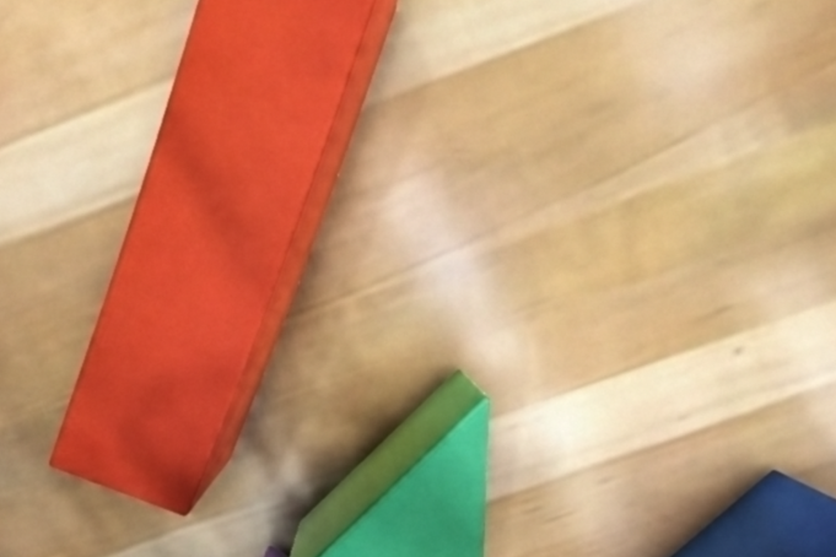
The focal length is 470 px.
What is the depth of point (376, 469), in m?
0.14
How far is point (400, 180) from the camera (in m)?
0.14
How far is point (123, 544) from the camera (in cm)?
15.7
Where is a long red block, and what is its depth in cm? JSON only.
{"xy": [204, 222], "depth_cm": 10.8}
